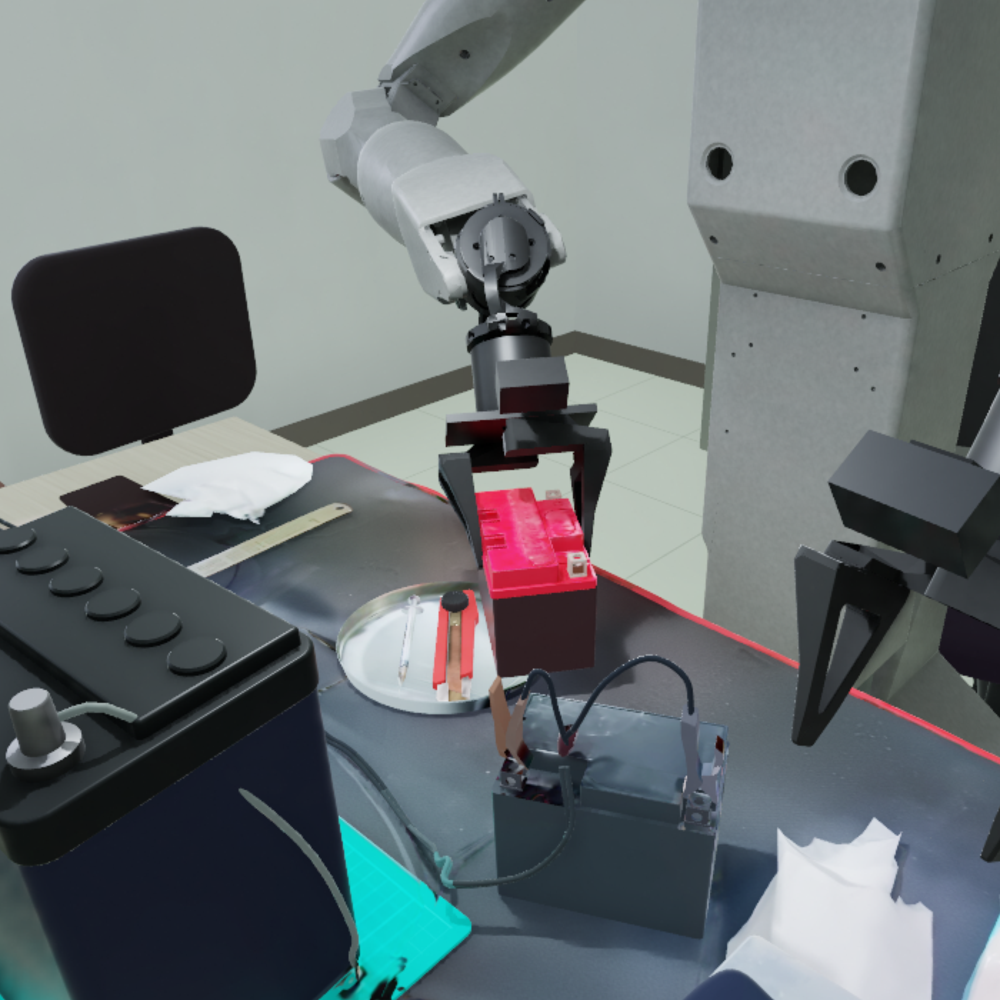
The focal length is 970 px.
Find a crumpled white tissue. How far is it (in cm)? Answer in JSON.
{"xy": [229, 482], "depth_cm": 95.3}
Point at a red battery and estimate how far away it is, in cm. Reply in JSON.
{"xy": [520, 636], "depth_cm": 63.6}
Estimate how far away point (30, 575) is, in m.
0.431
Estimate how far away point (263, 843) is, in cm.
40.0
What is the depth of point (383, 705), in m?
0.663
